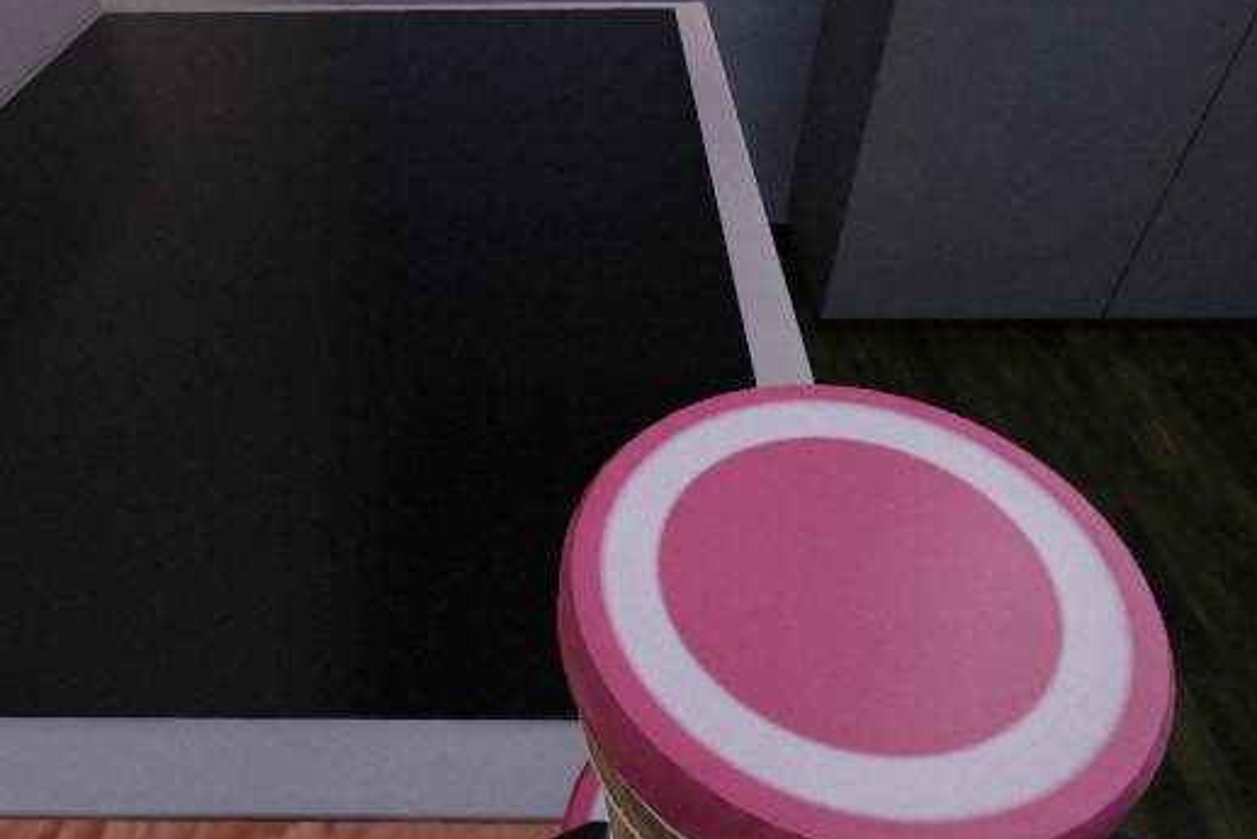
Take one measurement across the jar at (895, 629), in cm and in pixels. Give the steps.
Actual size ≈ 8.1 cm
Endpoints: (603, 792), (1101, 515)
Size in pixels = √((1101 − 603)² + (792 − 515)²) = 570 px
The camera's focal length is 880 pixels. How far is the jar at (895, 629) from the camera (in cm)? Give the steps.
Distance = focal length × actual size / size in pixels = 880 × 8.1 / 570 = 12.5 cm
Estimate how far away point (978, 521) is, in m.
0.13
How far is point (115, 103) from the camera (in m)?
0.67
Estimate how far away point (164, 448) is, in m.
0.40
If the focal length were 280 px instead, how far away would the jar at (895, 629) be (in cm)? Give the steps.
Distance = focal length × actual size / size in pixels = 280 × 8.1 / 570 = 4.0 cm
